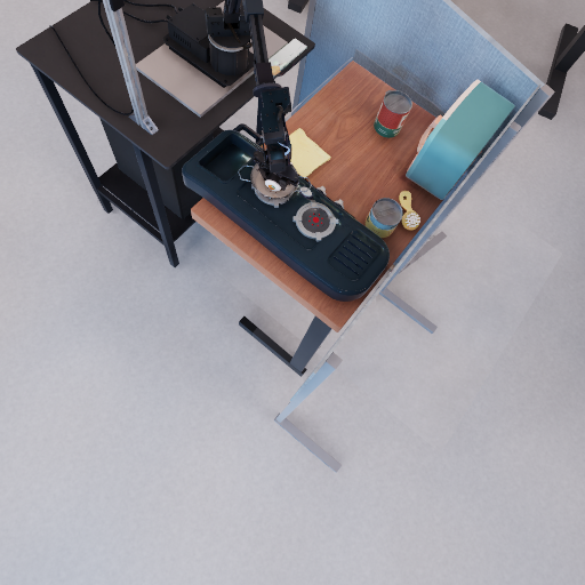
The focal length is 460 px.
> How far off is the red tomato sauce can at [386, 121] from whoever took this picture, in metres?
Depth: 1.04 m.
> which one closer to camera, the surface at [346, 405] or the yellow brush at [409, 219]?
Pretty sure it's the yellow brush at [409, 219].
> For this image, is the surface at [443, 264] less than 0.75 m away from the camera?
No.
